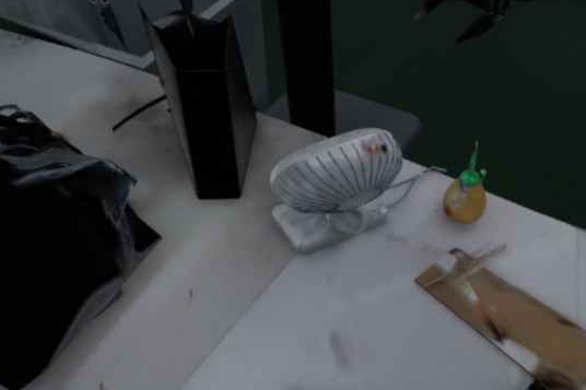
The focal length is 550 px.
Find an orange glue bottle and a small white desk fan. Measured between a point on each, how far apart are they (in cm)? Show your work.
Orange glue bottle: at (456, 203), depth ≈ 77.1 cm
Small white desk fan: at (314, 176), depth ≈ 63.0 cm
Offset in the image plane ≈ 19.5 cm
Depth offset = 77.1 − 63.0 = 14.1 cm
Distance = √(offset in the image plane² + depth offset²) = √(19.5² + 14.1²) = 24.1 cm
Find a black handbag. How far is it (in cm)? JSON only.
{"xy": [219, 121], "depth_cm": 74.5}
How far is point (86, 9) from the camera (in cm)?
197.5
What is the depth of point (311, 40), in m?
1.320
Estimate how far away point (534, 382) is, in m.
0.640
